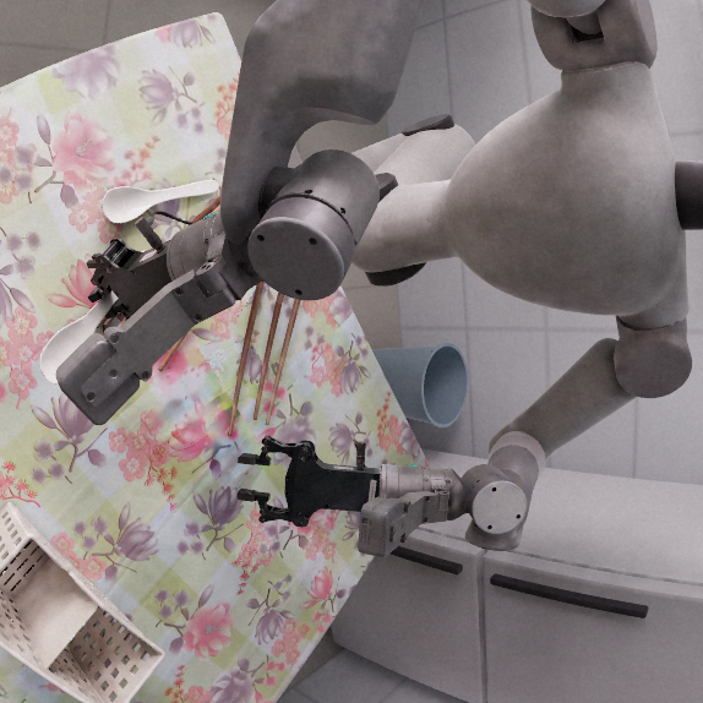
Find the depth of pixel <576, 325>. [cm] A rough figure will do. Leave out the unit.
153
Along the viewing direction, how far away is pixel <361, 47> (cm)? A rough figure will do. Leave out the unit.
24
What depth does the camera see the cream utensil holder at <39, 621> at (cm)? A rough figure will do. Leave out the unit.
36
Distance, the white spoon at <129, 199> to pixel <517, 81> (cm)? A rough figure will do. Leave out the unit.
148
